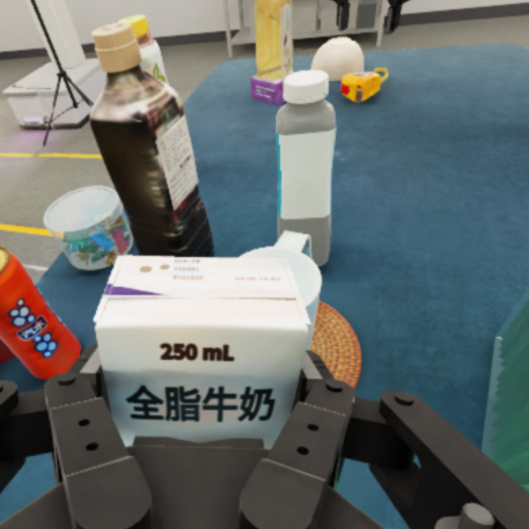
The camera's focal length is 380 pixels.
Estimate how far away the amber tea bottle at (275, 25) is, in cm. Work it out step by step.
True size ≈ 6.8 cm
Edges: (255, 26), (292, 25)
Size in the image = √((292 − 255)² + (26 − 25)²) = 37 px
Distance from the camera = focal length × true size / size in the image = 380 × 6.8 / 37 = 69.8 cm
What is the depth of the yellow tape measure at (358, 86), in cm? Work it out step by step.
True size ≈ 7.6 cm
Edges: (341, 89), (381, 83)
Size in the image = √((381 − 341)² + (89 − 83)²) = 40 px
Distance from the camera = focal length × true size / size in the image = 380 × 7.6 / 40 = 72.2 cm
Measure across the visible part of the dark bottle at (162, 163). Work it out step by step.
True size ≈ 7.9 cm
Edges: (109, 176), (193, 157)
Size in the image = √((193 − 109)² + (176 − 157)²) = 86 px
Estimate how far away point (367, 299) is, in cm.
41.0
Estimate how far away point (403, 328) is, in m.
0.380
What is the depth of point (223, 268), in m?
0.135
